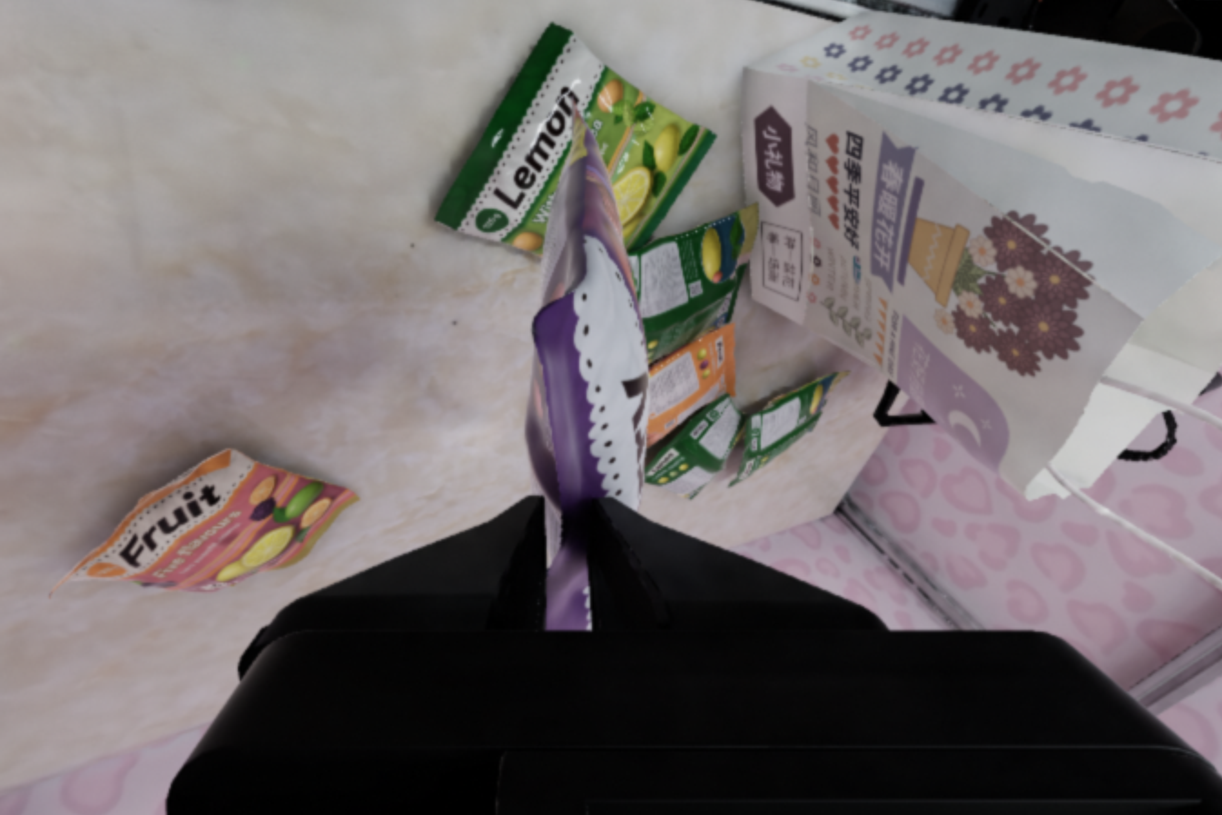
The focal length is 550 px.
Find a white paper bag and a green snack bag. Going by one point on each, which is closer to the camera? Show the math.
White paper bag: pixel (986, 253), depth ~ 27.0 cm
Green snack bag: pixel (768, 429), depth ~ 62.2 cm
Depths: 27.0 < 62.2
Answer: white paper bag
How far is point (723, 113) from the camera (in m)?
0.410
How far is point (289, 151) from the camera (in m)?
0.304
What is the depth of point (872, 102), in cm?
31.7
